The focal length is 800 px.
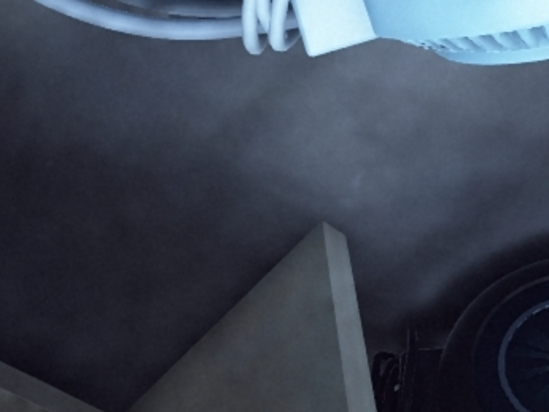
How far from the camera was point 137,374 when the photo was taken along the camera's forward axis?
0.37 meters

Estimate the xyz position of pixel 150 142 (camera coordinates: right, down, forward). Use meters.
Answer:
(-0.046, -0.024, 0.292)

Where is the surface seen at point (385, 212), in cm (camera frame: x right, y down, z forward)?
(4.3, 0.2, 31.6)

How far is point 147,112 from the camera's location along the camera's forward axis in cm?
28.4

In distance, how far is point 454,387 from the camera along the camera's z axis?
11.76 inches

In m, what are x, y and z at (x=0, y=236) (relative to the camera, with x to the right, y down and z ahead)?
(-0.109, 0.012, 0.316)

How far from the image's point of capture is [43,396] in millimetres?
329

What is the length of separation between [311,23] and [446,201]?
145mm

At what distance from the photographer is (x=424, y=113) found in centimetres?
28.9

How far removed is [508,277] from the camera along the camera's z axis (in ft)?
1.04

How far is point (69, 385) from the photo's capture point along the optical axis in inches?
14.58

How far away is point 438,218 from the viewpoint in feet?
1.05

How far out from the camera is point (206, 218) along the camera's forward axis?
315 mm
